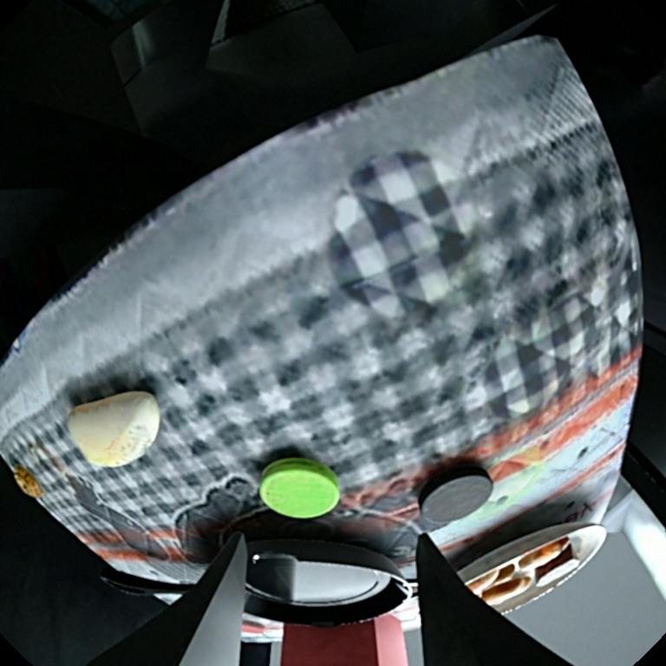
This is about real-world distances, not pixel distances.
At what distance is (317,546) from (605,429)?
0.201m

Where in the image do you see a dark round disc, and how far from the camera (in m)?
(456, 484), 0.137 m

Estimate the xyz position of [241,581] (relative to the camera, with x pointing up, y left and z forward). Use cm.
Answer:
(-8.2, 3.0, 7.6)

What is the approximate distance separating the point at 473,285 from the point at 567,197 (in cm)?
6.2

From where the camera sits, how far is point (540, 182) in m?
0.094

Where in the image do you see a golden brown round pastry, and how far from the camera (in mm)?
[36, 487], 157 mm

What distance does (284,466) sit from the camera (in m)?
0.132

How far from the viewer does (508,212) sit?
0.099m

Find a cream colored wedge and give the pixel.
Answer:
(105, 432)

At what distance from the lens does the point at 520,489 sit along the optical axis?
0.511 ft

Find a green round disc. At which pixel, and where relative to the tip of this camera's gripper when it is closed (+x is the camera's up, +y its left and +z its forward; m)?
(289, 486), offset (-0.001, 0.020, 0.048)

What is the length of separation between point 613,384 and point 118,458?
28.2cm

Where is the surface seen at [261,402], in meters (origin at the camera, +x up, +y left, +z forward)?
(-0.030, 0.030, 0.127)

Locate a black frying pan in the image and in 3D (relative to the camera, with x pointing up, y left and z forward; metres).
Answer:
(314, 596), at (-0.221, 0.016, 0.193)

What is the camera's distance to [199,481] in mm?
146

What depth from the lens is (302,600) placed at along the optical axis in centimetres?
19.8

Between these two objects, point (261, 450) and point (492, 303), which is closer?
point (492, 303)

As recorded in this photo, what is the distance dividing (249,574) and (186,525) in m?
0.065

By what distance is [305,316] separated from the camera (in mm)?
113

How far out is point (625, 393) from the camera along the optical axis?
133 mm

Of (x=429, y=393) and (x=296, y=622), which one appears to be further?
(x=296, y=622)

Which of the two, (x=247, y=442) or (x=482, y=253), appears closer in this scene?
(x=482, y=253)
